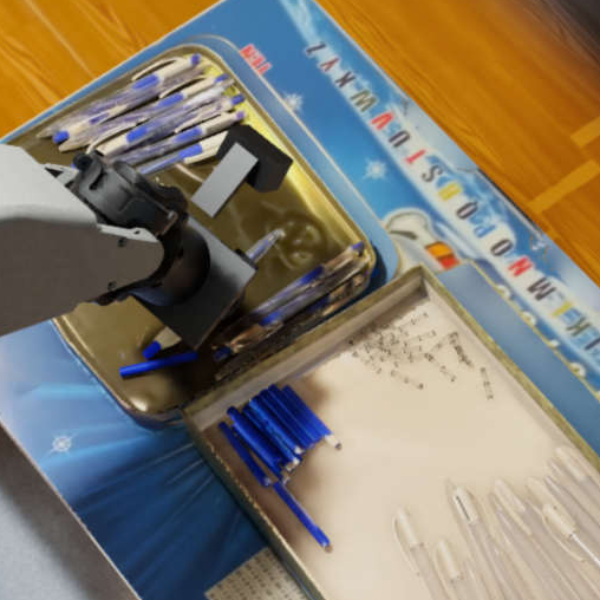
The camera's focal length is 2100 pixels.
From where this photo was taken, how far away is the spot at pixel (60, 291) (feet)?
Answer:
I'd say 4.0 feet.
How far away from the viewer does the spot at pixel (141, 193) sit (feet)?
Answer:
4.1 feet, roughly.
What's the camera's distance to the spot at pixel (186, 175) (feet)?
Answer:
That's 5.1 feet.
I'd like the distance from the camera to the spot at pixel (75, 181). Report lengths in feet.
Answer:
I'd estimate 4.1 feet.
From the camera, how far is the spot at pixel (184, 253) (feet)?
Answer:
It's about 4.4 feet away.
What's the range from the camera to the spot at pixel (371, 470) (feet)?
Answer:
Close to 4.7 feet.
